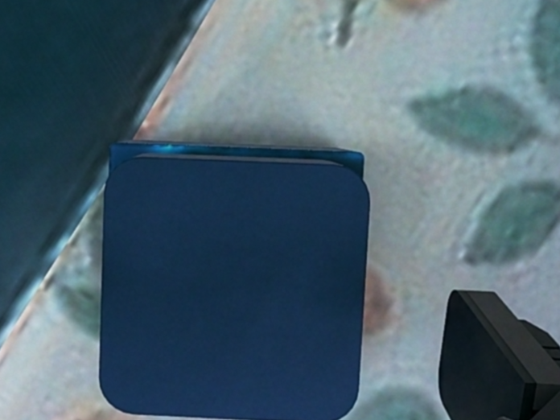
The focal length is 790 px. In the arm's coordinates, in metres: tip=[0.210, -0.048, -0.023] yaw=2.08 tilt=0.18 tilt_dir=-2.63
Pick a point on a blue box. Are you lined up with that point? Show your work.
Blue box: at (249, 285)
Spot straight below the gripper: (213, 289)
Gap right in the picture ≈ 0.008 m
Gap up in the picture ≈ 0.001 m
Picture right, in the arm's axes = (cos(yaw), sin(yaw)) = (cos(2.08), sin(2.08)) = (-0.487, 0.873)
Picture up, in the arm's axes = (-sin(yaw), cos(yaw)) = (-0.873, -0.487)
Move = gap right * picture right + gap up * picture up = 0.008 * (-0.487, 0.873) + 0.001 * (-0.873, -0.487) = (-0.005, 0.006) m
Target = tip + move = (0.210, -0.048) + (-0.005, 0.006) = (0.205, -0.042) m
Length of the move = sqrt((-0.005)^2 + 0.006^2) = 0.008 m
Lined up (within 0.02 m)? 0.008 < 0.02, so yes
